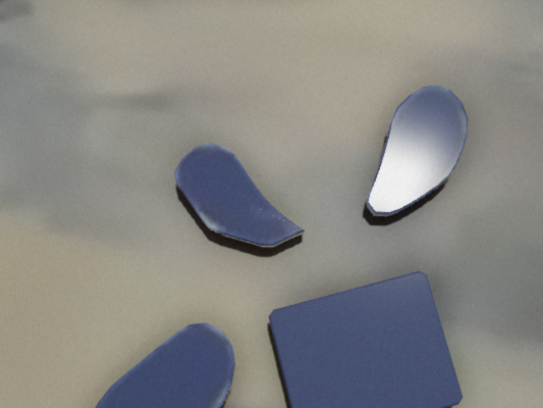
I'd like the distance from the camera to the surface at (223,379). -> About 0.101 metres.
Quick one: depth of the surface at (415,169)? -> About 0.105 metres.
distance from the surface at (336,401) to the surface at (415,169)? -> About 0.033 metres.
